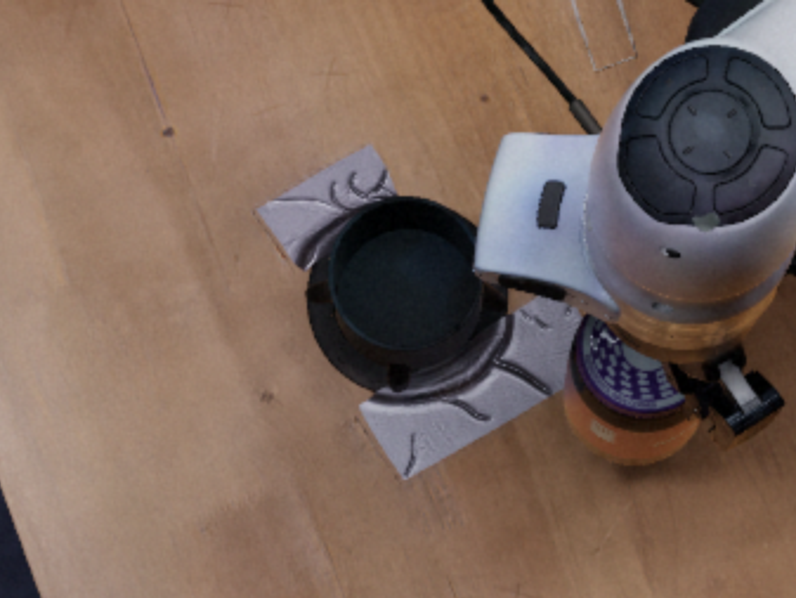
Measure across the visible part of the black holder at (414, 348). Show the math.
Actual size ~ 16.5 cm
Edge pixels: (347, 157), (504, 422)
Size in the image = sqrt((504 - 347)**2 + (422 - 157)**2) = 308 px
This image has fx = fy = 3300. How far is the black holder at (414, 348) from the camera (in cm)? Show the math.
Distance = focal length * actual size / size in the image = 3300 * 16.5 / 308 = 176.8 cm
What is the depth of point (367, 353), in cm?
170.9
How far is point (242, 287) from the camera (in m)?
1.75
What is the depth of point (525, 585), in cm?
171.2
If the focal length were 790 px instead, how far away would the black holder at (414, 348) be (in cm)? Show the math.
Distance = focal length * actual size / size in the image = 790 * 16.5 / 308 = 42.3 cm
